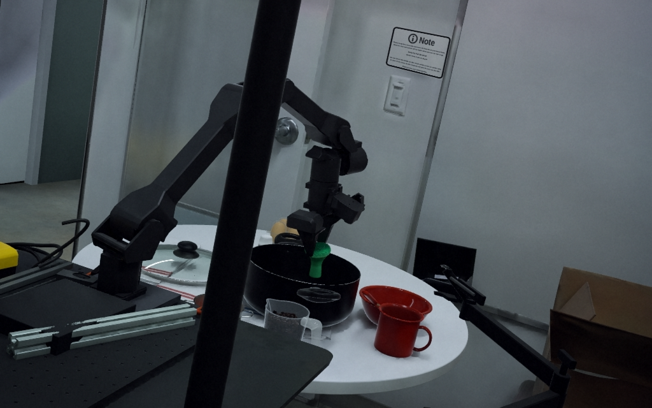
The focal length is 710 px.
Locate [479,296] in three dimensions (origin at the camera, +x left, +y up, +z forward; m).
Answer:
(-0.239, -0.143, 1.102)

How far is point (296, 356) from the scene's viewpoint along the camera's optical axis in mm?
1049

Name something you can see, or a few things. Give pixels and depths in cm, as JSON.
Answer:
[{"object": "red mug", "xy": [398, 335], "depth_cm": 136.0}, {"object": "green toy broccoli", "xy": [315, 270], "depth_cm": 144.4}]

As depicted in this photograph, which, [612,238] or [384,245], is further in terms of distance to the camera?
[384,245]

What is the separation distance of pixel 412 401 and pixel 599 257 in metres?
0.807

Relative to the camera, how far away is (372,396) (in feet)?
8.215

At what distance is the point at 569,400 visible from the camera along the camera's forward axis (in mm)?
1405

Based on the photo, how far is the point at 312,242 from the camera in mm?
1396

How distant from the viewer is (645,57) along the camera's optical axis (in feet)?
6.571

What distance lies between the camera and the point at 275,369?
99.1 centimetres

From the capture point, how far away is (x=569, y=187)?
6.988 ft

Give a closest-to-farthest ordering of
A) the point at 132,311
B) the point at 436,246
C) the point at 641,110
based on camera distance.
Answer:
the point at 132,311, the point at 641,110, the point at 436,246

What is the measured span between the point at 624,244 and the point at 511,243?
32.7cm

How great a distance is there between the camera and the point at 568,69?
2095 mm

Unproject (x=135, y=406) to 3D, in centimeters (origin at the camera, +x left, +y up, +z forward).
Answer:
(22.2, -23.5, 82.2)

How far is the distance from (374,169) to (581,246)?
2.317ft

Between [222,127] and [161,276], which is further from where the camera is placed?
[161,276]

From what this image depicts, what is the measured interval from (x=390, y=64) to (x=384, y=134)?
9.21 inches
